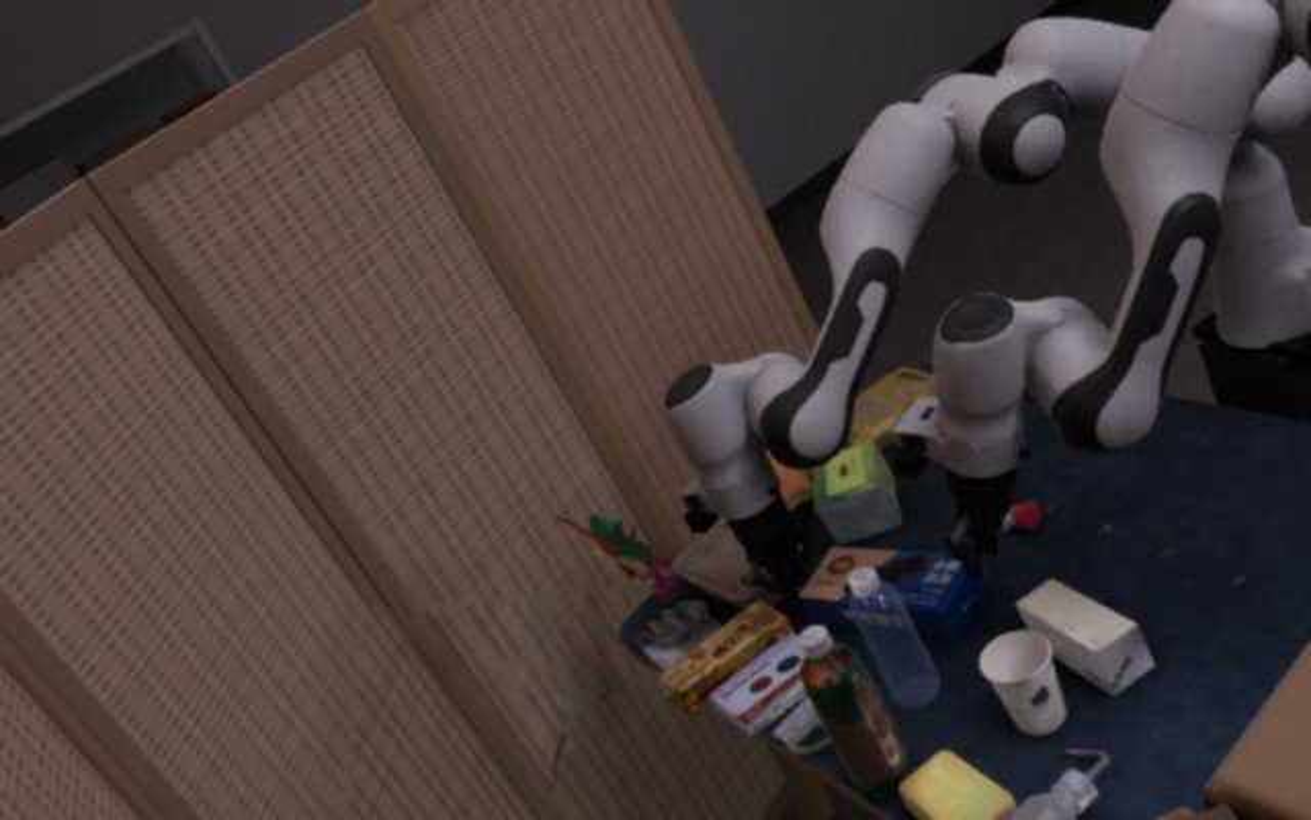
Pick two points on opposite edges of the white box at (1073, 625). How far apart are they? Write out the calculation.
Actual span ≈ 14.3 cm
Endpoints: (1026, 594), (1144, 673)
Apparent span = √((1144 − 1026)² + (673 − 594)²) = 142 px
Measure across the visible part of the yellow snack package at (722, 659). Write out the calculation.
Actual span ≈ 17.7 cm
Endpoints: (670, 701), (780, 613)
Apparent span = √((780 − 670)² + (701 − 613)²) = 141 px
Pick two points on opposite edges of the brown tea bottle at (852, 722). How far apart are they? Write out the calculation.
Actual span ≈ 6.6 cm
Endpoints: (828, 735), (886, 706)
Apparent span = √((886 − 828)² + (735 − 706)²) = 65 px
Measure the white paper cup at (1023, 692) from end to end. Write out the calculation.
Actual span ≈ 10.2 cm
Endpoints: (1009, 633), (1033, 733)
Apparent span = √((1033 − 1009)² + (733 − 633)²) = 103 px
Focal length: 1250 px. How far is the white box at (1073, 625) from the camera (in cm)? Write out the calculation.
Depth = focal length × actual span ÷ apparent span = 1250 × 14.3 ÷ 142 = 125.9 cm
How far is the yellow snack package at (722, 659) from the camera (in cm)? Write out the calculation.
Depth = focal length × actual span ÷ apparent span = 1250 × 17.7 ÷ 141 = 156.9 cm
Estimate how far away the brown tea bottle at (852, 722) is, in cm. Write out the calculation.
Depth = focal length × actual span ÷ apparent span = 1250 × 6.6 ÷ 65 = 126.9 cm
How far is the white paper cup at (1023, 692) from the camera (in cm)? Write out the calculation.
Depth = focal length × actual span ÷ apparent span = 1250 × 10.2 ÷ 103 = 123.8 cm
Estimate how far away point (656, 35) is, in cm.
204.3
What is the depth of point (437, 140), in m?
1.82
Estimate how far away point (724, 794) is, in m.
2.22
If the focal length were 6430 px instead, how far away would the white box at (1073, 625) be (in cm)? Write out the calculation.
Depth = focal length × actual span ÷ apparent span = 6430 × 14.3 ÷ 142 = 647.5 cm
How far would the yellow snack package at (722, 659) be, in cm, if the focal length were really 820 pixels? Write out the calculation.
Depth = focal length × actual span ÷ apparent span = 820 × 17.7 ÷ 141 = 102.9 cm
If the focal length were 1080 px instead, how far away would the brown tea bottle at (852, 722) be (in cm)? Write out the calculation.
Depth = focal length × actual span ÷ apparent span = 1080 × 6.6 ÷ 65 = 109.7 cm
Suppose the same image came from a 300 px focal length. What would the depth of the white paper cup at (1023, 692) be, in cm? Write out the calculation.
Depth = focal length × actual span ÷ apparent span = 300 × 10.2 ÷ 103 = 29.7 cm
